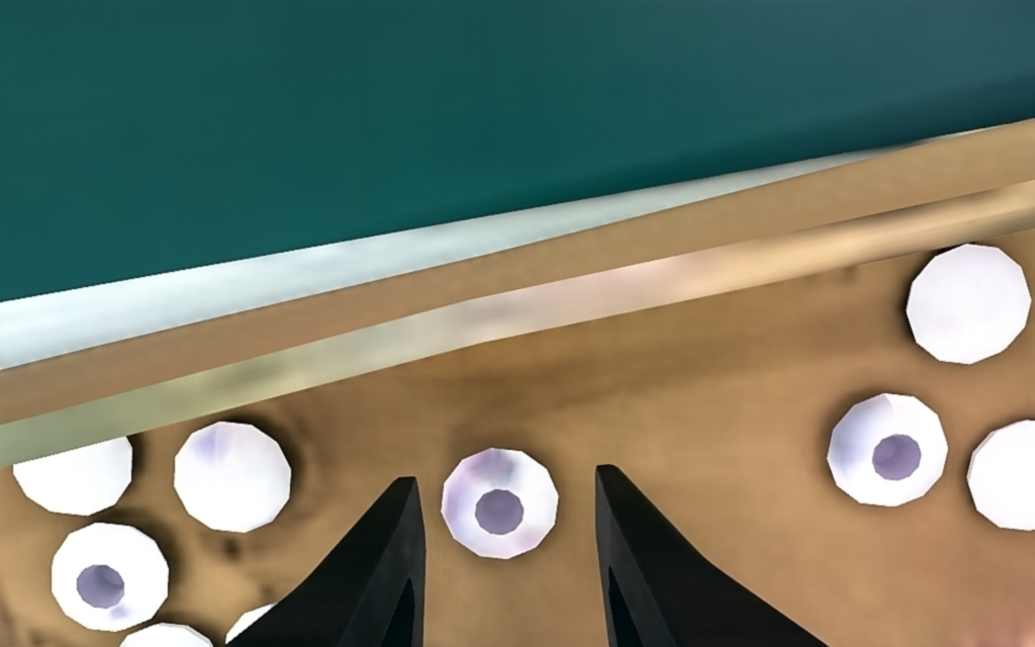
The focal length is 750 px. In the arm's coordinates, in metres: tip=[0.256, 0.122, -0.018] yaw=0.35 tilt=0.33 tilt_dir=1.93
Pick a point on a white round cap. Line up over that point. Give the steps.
White round cap: pixel (501, 516)
Where the gripper would land: (508, 490)
Gap right in the image ≈ -0.001 m
Gap up in the image ≈ -0.006 m
Image right, in the arm's axes = (cos(yaw), sin(yaw)) = (cos(0.35), sin(0.35)) = (0.939, 0.343)
Image up, in the arm's axes = (-sin(yaw), cos(yaw)) = (-0.343, 0.939)
Move = gap right × image right + gap up × image up = -0.001 × (0.939, 0.343) + (-0.006) × (-0.343, 0.939) = (0.001, -0.006) m
Goal = tip + move = (0.256, 0.122) + (0.001, -0.006) = (0.257, 0.116) m
Distance to move = √(0.001² + (-0.006)²) = 0.006 m
Already lined up (within 0.02 m)? 0.006 < 0.02, so yes
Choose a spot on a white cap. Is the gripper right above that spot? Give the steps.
White cap: pixel (250, 462)
Where the gripper would land: (508, 490)
Gap right in the image ≈ -0.040 m
Gap up in the image ≈ 0.007 m
Image right, in the arm's axes = (cos(yaw), sin(yaw)) = (cos(0.35), sin(0.35)) = (0.939, 0.343)
Image up, in the arm's axes = (-sin(yaw), cos(yaw)) = (-0.343, 0.939)
Move = gap right × image right + gap up × image up = -0.040 × (0.939, 0.343) + 0.007 × (-0.343, 0.939) = (-0.040, -0.007) m
Goal = tip + move = (0.256, 0.122) + (-0.040, -0.007) = (0.216, 0.115) m
Distance to move = √((-0.040)² + (-0.007)²) = 0.041 m
Lined up (within 0.02 m)? 0.041 ≥ 0.02, so no
